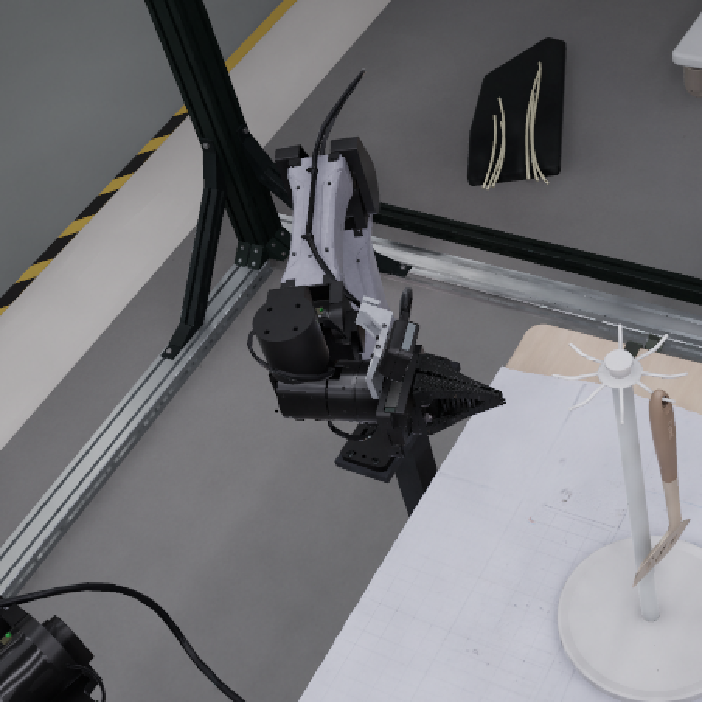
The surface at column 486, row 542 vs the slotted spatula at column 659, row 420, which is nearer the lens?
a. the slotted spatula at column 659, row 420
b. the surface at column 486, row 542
a.
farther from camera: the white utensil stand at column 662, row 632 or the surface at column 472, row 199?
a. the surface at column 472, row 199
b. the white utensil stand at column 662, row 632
a.
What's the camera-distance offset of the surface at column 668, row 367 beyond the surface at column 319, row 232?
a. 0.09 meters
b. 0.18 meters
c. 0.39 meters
c.
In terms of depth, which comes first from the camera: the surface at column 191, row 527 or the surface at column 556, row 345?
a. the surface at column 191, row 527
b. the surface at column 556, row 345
b.
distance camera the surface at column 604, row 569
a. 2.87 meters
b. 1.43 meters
b.
